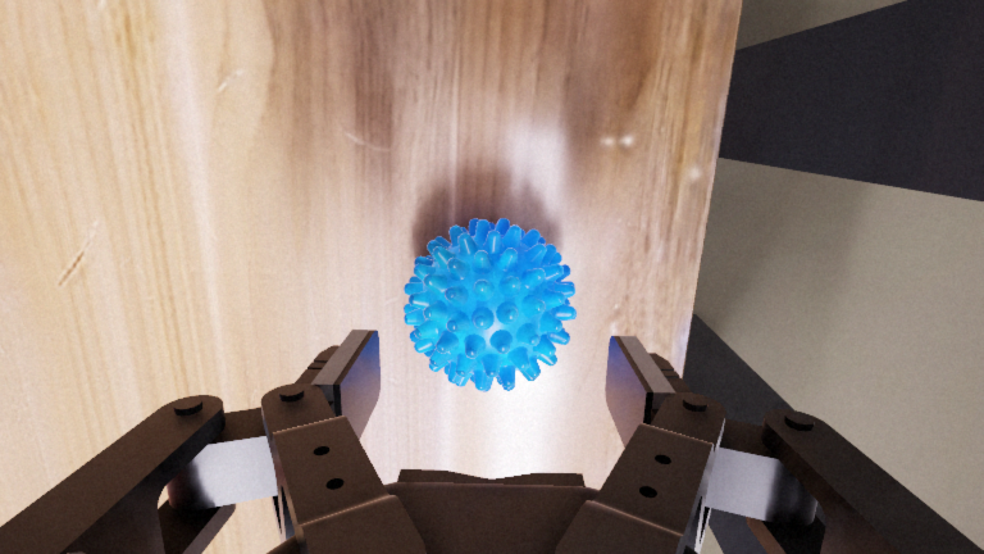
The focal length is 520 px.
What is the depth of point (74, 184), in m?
0.225
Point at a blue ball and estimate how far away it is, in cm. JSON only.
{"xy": [465, 304], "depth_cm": 17.9}
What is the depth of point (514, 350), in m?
0.183
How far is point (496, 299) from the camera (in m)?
0.178
